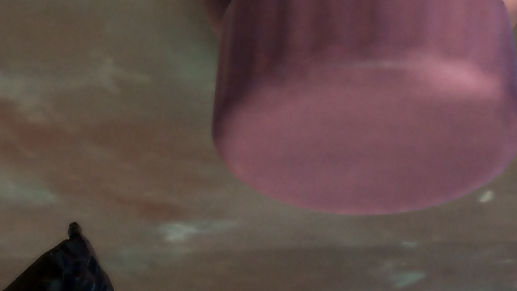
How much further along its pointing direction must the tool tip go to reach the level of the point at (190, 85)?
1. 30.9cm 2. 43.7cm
1
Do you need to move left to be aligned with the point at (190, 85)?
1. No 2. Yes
2
